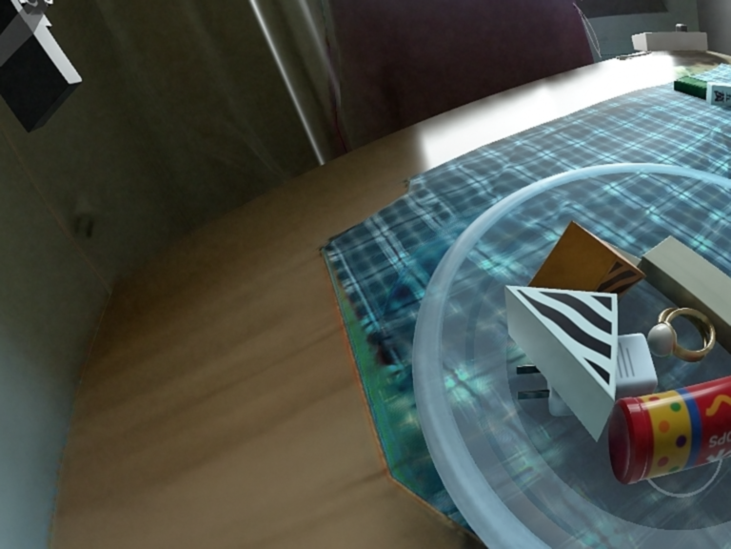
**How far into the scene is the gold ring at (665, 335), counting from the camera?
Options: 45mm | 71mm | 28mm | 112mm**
112mm

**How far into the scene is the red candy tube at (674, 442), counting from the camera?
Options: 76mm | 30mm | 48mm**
76mm

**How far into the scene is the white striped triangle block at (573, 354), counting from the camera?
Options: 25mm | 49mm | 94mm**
94mm

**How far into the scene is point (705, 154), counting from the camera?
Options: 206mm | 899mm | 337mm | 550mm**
206mm

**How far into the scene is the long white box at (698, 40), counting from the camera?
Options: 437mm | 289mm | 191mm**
437mm

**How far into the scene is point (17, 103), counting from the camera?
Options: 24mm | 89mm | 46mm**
46mm

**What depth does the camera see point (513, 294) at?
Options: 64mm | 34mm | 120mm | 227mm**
120mm

